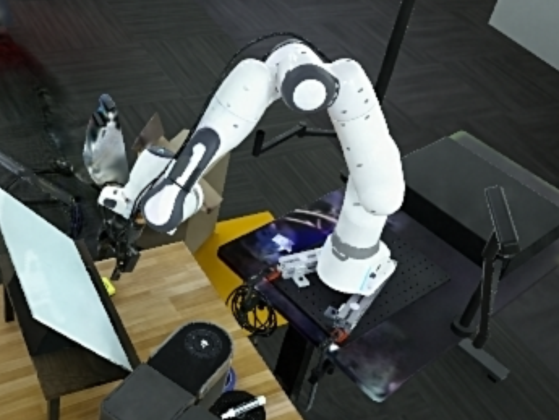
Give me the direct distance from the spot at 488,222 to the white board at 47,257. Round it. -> Straight line: 132 cm.
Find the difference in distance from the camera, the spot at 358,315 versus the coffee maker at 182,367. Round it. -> About 53 cm further away.
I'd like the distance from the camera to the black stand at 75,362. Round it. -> 149 cm, roughly.
